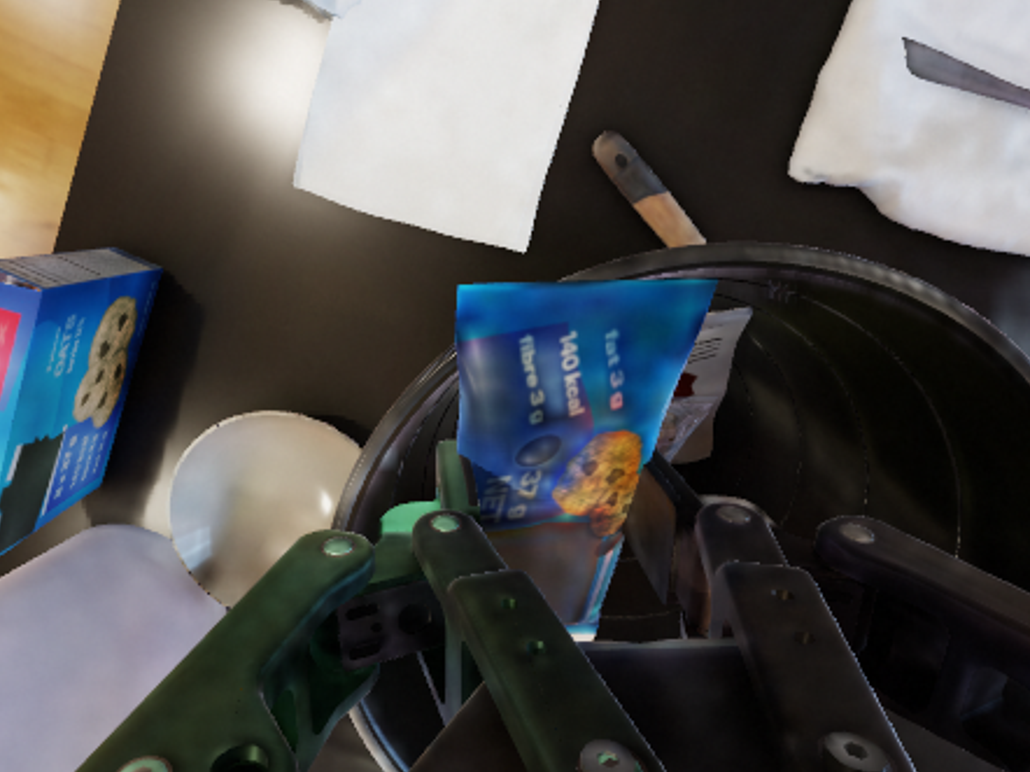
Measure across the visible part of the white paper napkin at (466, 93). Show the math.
True span ≈ 16.0 cm
Opposite edges: (324, 51), (563, 122)
Apparent span = √((563 - 324)² + (122 - 51)²) = 249 px
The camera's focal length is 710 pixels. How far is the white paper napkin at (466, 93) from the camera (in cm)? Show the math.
Depth = focal length · true span / apparent span = 710 · 16.0 / 249 = 45.6 cm
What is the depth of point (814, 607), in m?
0.097
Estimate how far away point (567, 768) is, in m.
0.071
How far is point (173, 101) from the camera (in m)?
0.486
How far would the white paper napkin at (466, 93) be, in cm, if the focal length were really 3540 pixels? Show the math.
Depth = focal length · true span / apparent span = 3540 · 16.0 / 249 = 227.5 cm
